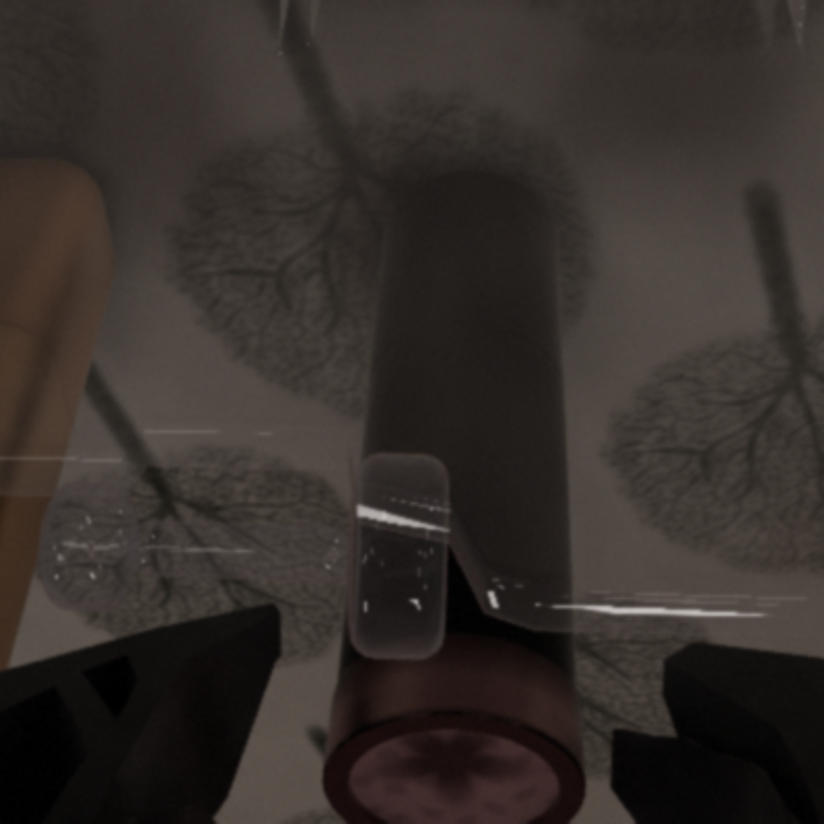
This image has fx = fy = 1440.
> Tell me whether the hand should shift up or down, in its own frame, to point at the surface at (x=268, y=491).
down
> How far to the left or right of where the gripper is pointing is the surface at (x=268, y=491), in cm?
left 2.8 cm
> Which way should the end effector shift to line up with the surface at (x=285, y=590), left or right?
left
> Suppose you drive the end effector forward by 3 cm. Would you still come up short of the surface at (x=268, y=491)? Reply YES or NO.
YES
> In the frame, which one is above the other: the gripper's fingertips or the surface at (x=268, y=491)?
the surface at (x=268, y=491)
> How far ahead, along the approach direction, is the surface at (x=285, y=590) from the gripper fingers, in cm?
9.0 cm
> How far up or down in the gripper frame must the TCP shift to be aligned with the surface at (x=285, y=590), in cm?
down 3.2 cm
